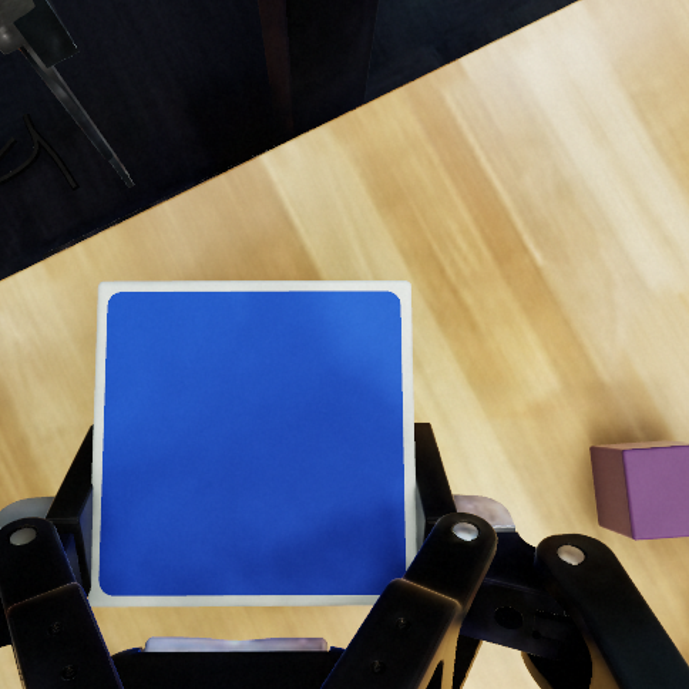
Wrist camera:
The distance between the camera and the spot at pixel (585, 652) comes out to 14cm.
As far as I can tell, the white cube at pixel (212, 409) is 15cm from the camera.
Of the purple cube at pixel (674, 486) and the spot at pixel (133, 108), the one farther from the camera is the spot at pixel (133, 108).
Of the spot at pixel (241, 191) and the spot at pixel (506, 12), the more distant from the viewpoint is the spot at pixel (506, 12).
